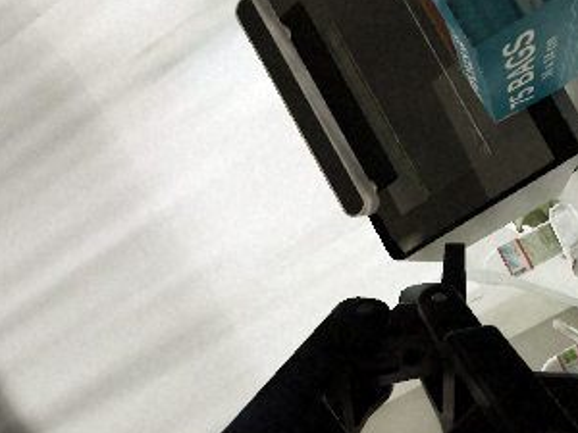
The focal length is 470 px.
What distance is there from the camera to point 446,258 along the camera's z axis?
14.0cm

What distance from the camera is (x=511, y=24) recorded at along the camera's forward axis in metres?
0.211

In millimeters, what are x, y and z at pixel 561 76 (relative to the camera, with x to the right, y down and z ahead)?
(183, -97, 289)

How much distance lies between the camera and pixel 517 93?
0.946ft

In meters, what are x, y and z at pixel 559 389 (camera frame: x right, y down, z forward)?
(0.052, 0.034, 0.077)

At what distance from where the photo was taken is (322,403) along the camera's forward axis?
8.5 centimetres

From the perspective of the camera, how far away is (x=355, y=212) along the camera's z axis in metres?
0.383

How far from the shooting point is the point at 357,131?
0.423 m

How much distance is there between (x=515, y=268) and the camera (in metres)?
0.697

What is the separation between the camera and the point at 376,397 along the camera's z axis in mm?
115

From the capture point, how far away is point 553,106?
327 mm
